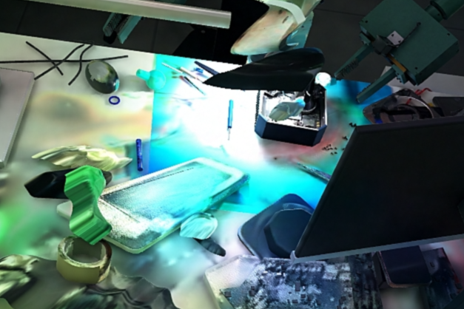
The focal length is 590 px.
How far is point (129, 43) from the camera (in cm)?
234.8
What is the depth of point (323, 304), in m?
0.879
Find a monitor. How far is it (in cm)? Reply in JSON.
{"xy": [425, 180], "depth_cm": 72.0}
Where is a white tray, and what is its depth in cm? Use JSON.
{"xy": [191, 187], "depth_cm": 98.7}
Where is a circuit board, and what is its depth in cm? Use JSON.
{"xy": [283, 304], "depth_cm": 87.2}
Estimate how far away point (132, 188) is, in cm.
97.4
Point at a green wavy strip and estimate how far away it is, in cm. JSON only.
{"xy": [87, 226], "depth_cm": 87.6}
